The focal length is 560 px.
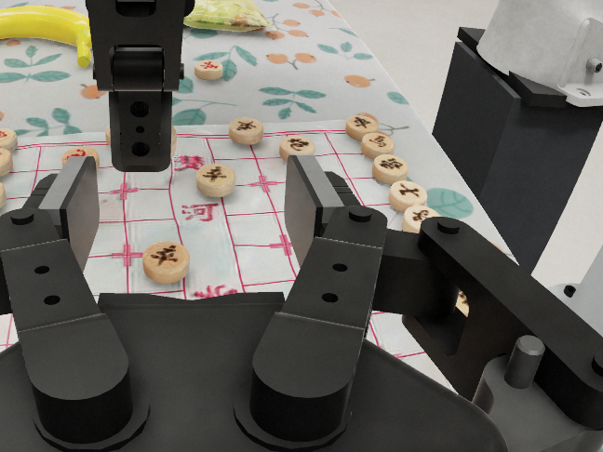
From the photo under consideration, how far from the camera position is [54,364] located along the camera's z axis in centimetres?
5.9

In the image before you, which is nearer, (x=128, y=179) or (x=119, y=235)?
(x=119, y=235)

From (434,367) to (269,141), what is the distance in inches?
8.16

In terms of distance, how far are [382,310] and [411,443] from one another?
57mm

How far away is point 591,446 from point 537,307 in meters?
0.026

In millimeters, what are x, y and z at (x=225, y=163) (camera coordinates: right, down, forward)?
(-50, -42, 370)

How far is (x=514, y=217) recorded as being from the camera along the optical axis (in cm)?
64.7

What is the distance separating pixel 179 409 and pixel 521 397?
0.053m

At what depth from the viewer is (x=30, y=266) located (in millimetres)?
81

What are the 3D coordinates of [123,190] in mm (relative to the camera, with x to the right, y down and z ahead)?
(-110, -22, 334)

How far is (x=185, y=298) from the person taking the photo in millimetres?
277

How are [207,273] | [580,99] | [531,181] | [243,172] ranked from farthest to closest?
[531,181] → [580,99] → [243,172] → [207,273]

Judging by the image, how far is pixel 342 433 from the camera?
0.066m

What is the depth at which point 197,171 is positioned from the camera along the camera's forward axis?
1.124ft

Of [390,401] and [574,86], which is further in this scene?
[574,86]

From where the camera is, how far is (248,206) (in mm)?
340

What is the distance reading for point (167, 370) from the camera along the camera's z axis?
7.3 centimetres
